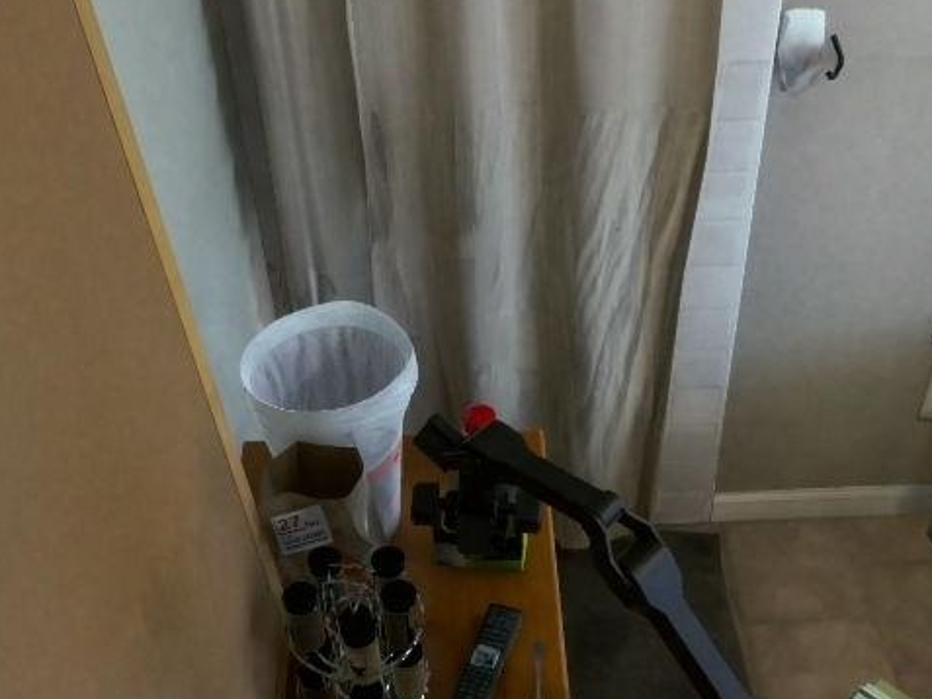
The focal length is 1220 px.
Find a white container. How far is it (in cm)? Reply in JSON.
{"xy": [352, 352], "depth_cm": 180.9}
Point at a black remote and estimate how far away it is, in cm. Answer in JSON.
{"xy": [473, 696], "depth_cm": 162.8}
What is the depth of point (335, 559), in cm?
154.5
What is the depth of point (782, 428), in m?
2.873
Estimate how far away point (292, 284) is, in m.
2.355
